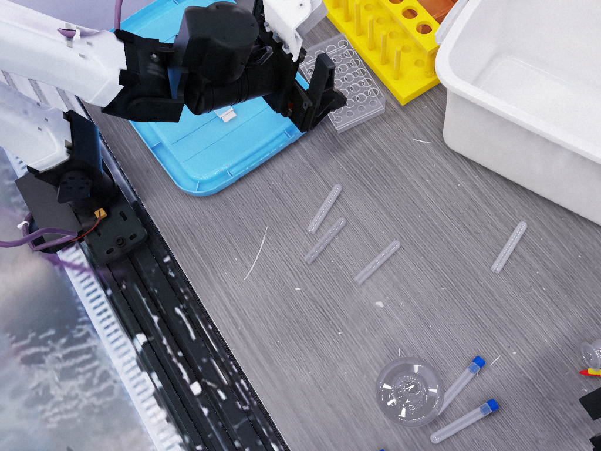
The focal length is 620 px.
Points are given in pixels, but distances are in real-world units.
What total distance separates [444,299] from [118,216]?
1.455 ft

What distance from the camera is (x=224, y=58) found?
616mm

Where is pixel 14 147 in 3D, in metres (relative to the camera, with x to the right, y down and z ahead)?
(-0.314, -0.086, 0.685)

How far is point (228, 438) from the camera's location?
0.748 meters

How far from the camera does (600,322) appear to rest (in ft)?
2.479

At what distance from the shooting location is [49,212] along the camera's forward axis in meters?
0.867

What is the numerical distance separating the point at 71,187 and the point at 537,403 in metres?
0.613

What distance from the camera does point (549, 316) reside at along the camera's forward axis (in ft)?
2.507

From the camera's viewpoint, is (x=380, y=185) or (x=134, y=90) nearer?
(x=134, y=90)

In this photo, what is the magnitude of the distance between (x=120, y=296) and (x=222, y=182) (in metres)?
0.208

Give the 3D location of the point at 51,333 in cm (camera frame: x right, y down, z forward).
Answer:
(-32.6, 14.1, 81.8)

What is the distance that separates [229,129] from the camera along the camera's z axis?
0.898 metres

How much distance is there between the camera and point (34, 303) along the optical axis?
836 millimetres

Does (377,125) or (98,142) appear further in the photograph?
(377,125)

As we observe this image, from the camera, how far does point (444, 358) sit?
2.487 feet

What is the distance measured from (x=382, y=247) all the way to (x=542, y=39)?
36.2 centimetres

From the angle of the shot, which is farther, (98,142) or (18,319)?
(18,319)

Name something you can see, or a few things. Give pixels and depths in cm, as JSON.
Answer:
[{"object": "clear glass container", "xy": [405, 381], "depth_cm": 66.4}, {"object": "uncapped clear test tube", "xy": [517, 236], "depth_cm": 79.3}]
